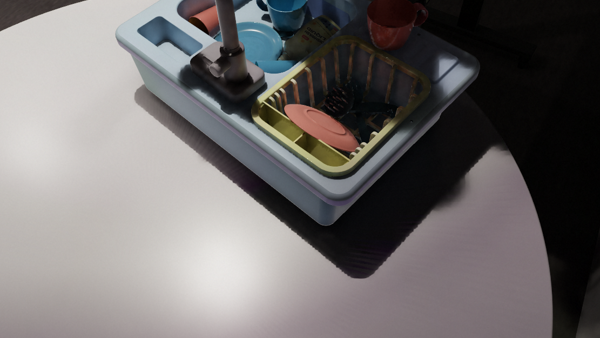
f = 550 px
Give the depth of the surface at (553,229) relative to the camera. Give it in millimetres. around 1823 mm
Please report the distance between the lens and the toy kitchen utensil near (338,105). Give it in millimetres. around 678 mm
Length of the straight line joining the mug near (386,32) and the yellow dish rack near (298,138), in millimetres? around 167 mm
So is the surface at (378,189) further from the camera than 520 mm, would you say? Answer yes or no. yes
